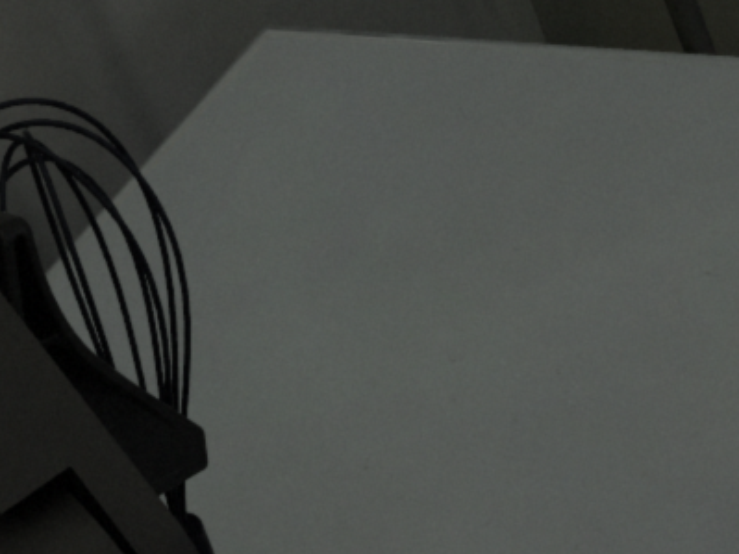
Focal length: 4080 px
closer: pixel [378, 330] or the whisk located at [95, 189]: the whisk located at [95, 189]
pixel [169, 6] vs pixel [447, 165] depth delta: 39 centimetres
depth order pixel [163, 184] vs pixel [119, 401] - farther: pixel [163, 184]
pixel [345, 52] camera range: 182 centimetres
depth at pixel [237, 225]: 174 centimetres
